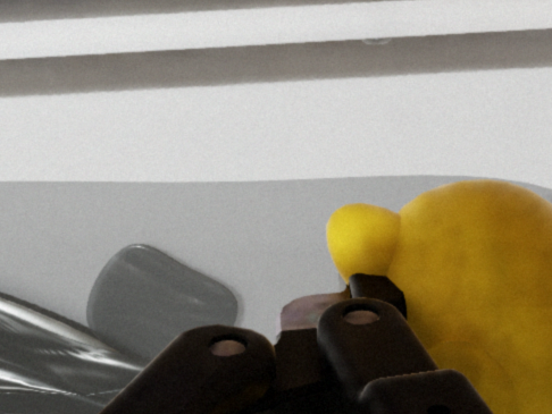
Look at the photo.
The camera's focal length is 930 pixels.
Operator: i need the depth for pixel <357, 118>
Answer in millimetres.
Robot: 298 mm.
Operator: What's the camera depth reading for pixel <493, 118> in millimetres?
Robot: 297 mm.
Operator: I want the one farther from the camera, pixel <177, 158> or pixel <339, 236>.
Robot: Pixel <177, 158>.
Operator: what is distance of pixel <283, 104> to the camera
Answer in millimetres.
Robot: 297 mm.
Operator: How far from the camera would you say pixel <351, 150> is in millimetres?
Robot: 300 mm.
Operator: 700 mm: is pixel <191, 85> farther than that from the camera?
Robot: Nope.
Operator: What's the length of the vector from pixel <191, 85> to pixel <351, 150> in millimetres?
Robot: 55 mm.
